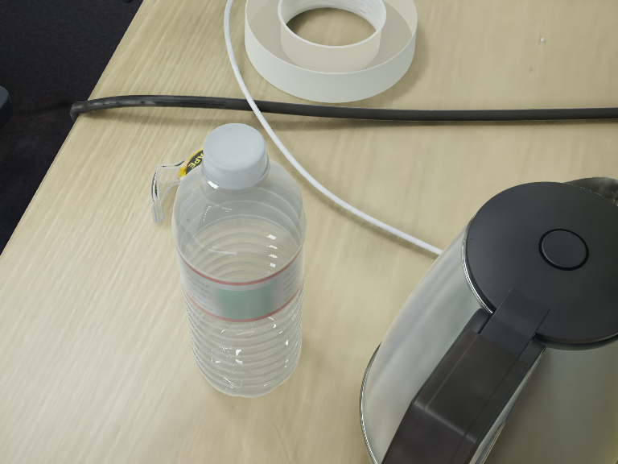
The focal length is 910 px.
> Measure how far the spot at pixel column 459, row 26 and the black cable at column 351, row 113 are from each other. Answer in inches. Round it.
about 5 in
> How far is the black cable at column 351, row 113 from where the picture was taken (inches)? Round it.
about 25 in
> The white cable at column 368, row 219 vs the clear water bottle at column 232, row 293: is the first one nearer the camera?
no
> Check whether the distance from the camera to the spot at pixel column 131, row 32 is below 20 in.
no
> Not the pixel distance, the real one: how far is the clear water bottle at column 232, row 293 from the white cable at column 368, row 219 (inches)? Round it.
about 7 in
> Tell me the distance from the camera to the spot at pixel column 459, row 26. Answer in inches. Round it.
about 28 in
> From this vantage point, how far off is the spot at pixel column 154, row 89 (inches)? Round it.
about 26 in
